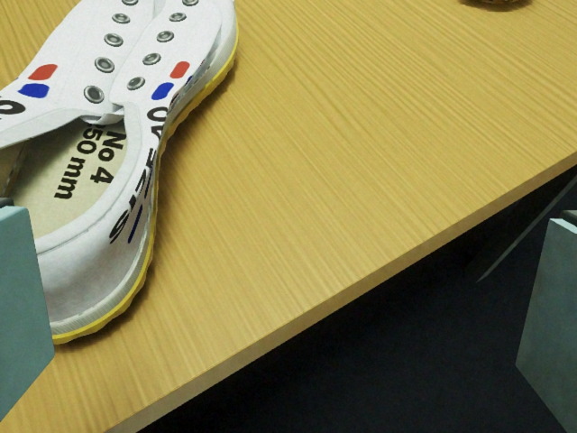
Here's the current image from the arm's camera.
Please report the distance between the lens and the spot at pixel column 485, row 10. A rough figure will do. Spell it out. eleven inches
What's the distance between the spot at pixel column 527, row 20 and the spot at pixel column 199, row 184? A rough figure will do. Spell it out. ten inches
Give me the range from the camera to the spot at pixel column 402, row 266. A rough figure will do. Spell it out. eight inches
Estimate the distance that separates the spot at pixel column 197, row 313 and the spot at pixel column 402, row 266. A rough figure will do. Spell it out. four inches
Give me the depth of the spot at pixel column 199, row 184. A rough figure will do. Spell it out. eight inches
Figure out whether the spot at pixel column 248, row 305 or the spot at pixel column 527, row 20 is nearer the camera. the spot at pixel column 248, row 305
How far from the camera would you say the spot at pixel column 334, row 426 is? A rough figure will do. Spell it out. thirty-two inches
What's the distance from my viewpoint to the spot at pixel column 197, row 313? A rough figure will do. Spell it out. seven inches
